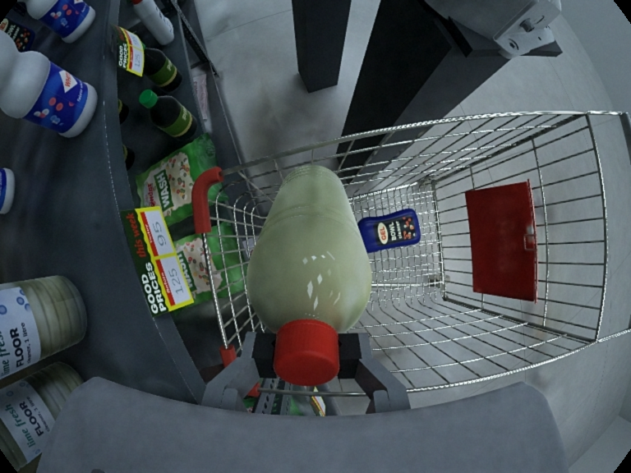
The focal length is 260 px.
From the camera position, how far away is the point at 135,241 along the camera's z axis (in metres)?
0.206

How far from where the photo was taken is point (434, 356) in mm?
1087

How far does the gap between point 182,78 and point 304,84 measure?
0.629 metres

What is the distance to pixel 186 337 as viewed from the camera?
0.589m

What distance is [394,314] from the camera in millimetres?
1081

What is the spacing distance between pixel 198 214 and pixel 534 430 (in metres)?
0.366

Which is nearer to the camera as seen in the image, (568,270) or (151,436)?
(151,436)

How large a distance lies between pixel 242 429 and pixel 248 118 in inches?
46.64

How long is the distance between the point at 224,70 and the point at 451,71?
117.8 cm

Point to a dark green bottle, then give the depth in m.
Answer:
(168, 79), 0.518 m

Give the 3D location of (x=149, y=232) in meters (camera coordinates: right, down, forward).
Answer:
(-0.167, -0.004, 0.227)

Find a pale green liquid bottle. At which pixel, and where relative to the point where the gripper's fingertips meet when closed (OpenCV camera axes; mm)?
[317,268], offset (5, -36, 3)

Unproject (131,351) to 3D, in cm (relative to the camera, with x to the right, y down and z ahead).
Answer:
(-18.5, 11.7, 20.1)

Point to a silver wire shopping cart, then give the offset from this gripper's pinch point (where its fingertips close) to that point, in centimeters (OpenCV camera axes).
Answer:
(503, 231), offset (39.3, -6.1, 32.3)

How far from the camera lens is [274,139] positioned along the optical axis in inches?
41.82

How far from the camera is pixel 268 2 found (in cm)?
104.4

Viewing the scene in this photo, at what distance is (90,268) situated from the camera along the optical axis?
0.199m

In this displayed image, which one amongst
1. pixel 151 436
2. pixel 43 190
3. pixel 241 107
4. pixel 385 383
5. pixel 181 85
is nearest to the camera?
pixel 151 436

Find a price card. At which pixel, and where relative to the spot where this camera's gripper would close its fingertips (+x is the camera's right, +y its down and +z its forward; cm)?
(135, 53), offset (-24.6, -30.6, 11.7)

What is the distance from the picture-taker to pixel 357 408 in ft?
3.576

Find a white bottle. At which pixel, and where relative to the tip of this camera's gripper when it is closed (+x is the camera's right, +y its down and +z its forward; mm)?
[59, 108], offset (-246, -176, 21)

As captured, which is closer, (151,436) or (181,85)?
(151,436)
